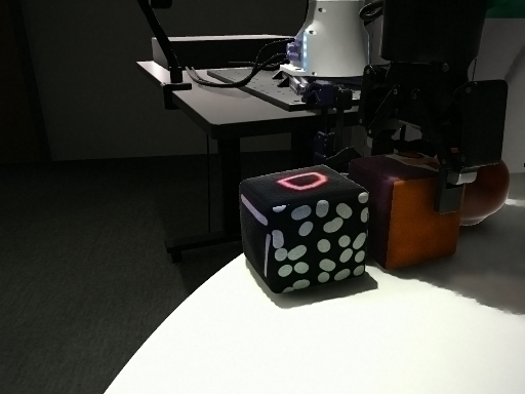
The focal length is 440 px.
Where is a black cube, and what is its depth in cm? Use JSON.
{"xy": [286, 220], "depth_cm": 31.4}
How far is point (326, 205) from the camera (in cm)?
32.1
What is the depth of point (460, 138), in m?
0.33
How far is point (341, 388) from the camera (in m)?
0.25
